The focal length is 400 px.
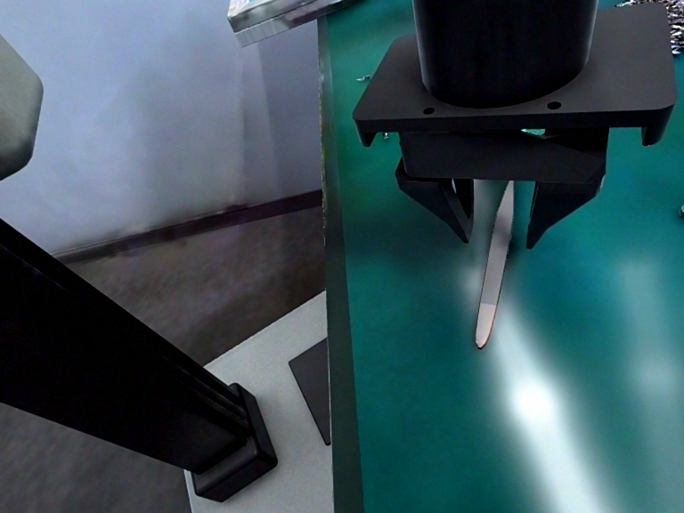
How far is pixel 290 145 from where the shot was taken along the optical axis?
1.28 metres

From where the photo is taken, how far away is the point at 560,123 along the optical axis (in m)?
0.12

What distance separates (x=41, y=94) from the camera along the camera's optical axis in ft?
1.13

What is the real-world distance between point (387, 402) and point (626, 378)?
106mm

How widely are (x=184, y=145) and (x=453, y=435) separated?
1.31 m

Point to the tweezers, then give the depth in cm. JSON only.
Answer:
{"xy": [498, 244], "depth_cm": 22.8}

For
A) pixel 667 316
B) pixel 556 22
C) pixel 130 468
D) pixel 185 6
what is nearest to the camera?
pixel 556 22

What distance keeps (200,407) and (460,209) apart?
527 mm

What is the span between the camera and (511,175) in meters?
0.15

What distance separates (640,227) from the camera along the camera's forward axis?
8.47 inches

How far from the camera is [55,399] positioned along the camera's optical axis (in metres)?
0.44

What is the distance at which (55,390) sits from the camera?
0.43m

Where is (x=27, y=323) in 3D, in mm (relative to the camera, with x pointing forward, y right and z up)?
(369, -293, -63)

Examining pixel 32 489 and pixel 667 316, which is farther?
pixel 32 489

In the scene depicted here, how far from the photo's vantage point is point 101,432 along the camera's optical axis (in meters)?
0.50

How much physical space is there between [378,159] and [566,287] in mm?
171

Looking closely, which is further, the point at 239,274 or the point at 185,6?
the point at 239,274

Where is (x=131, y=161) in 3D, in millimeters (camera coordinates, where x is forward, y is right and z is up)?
(1324, -704, 317)
